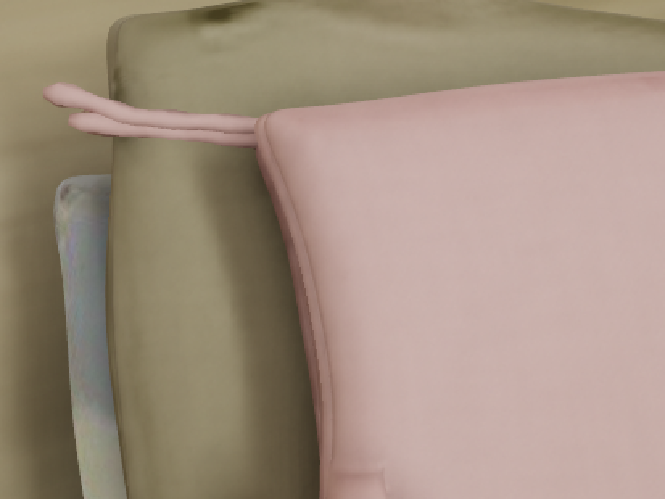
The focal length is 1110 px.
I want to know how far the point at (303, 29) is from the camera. ~185mm
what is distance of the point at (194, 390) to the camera ~177mm
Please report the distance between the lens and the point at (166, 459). ~177mm
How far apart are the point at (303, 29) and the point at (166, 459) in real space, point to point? ~74mm
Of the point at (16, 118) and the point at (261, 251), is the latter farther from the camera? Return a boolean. false
